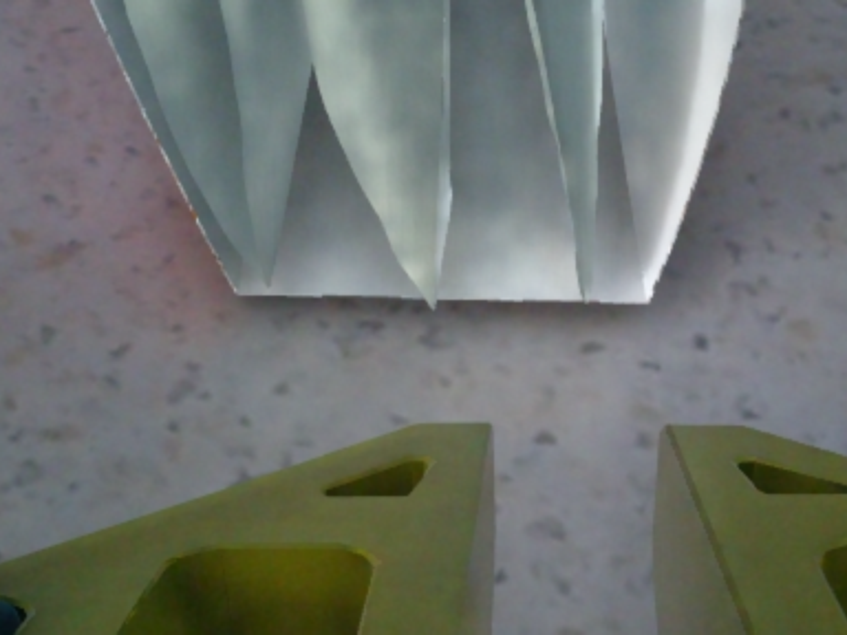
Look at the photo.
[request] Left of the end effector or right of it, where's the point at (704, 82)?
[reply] Pretty sure it's right.
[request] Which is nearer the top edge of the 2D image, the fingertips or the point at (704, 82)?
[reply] The point at (704, 82) is nearer the top of the 2D image than the fingertips.
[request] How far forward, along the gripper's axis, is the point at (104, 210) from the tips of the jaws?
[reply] The point at (104, 210) is 8 cm ahead.
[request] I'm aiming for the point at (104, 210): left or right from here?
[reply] Confirmed: left.
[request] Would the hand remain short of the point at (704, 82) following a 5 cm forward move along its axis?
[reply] Yes
